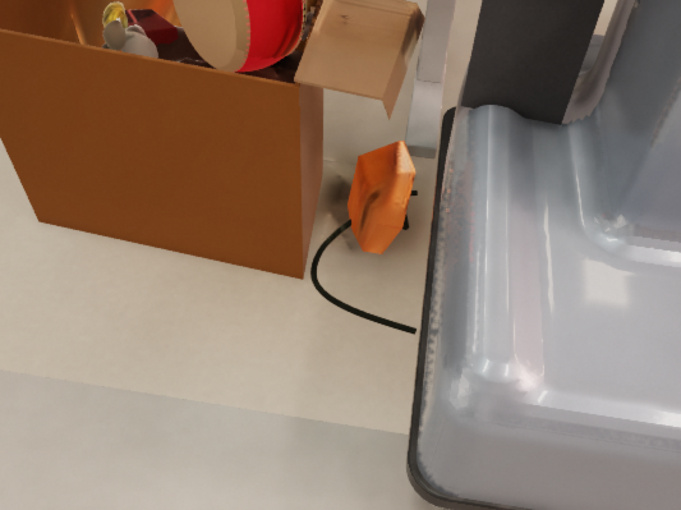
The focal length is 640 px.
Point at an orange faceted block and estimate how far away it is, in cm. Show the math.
Location: (395, 169)
Endpoints: (367, 251), (391, 143)
Apparent size = √((391 - 367)² + (251 - 143)²) = 111 px
Real size ≈ 20.0 cm
Distance = focal length × real size / apparent size = 640 × 20.0 / 111 = 115.3 cm
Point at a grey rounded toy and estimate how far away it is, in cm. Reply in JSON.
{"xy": [115, 40], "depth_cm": 94.0}
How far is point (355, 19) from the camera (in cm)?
94.0
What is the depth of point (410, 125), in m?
1.381
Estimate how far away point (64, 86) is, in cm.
91.4
